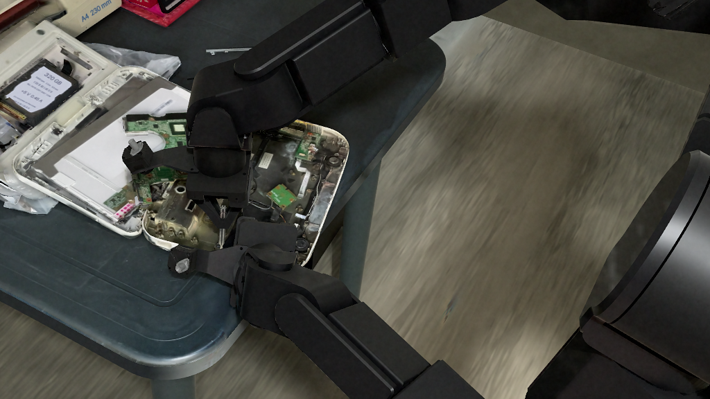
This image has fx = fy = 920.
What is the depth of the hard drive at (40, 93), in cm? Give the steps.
Physical size: about 6.8 cm
Edge pixels: (24, 72), (53, 110)
Size in pixels = sqrt((53 - 24)^2 + (110 - 72)^2) = 48 px
Depth = focal length * physical size / size in pixels = 920 * 6.8 / 48 = 130.3 cm
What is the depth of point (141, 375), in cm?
104.0
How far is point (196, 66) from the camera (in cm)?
141.0
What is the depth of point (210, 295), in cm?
109.3
